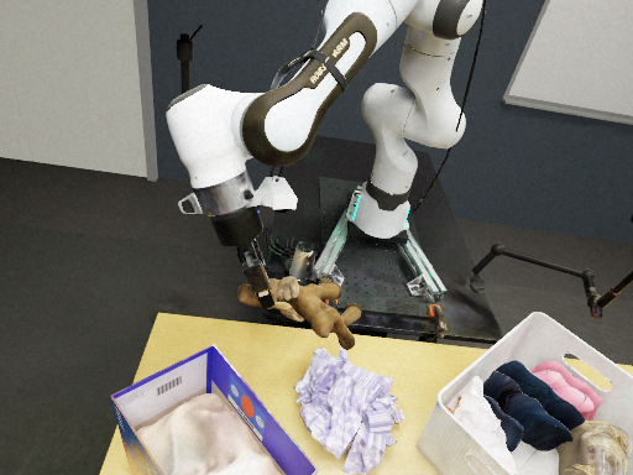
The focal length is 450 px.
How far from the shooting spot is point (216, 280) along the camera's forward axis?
2121 mm

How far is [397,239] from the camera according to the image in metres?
1.255

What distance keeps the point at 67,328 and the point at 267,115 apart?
1.613 metres

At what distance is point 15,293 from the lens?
1.867 metres

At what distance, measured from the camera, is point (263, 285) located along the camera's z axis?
703mm

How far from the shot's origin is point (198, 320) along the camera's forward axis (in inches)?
39.45

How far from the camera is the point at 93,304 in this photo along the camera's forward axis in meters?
1.890

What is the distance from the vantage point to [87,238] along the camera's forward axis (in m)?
2.194

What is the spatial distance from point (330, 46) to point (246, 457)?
0.576 meters

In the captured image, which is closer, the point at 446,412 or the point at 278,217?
the point at 446,412

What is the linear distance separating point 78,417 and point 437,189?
1.488 meters

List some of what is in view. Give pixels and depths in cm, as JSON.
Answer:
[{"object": "steel cup", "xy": [304, 270], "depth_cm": 113.0}, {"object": "brown plush toy", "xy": [304, 301], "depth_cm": 77.0}]

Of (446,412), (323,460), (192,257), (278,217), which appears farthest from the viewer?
(192,257)

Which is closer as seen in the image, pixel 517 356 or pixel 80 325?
pixel 517 356

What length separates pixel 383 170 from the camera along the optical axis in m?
1.137

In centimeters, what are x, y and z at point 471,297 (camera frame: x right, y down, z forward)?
(42.2, 16.3, 121.2)

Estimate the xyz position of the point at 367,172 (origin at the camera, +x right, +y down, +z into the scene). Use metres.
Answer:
(0.191, -0.242, 1.663)

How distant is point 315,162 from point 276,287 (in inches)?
38.15
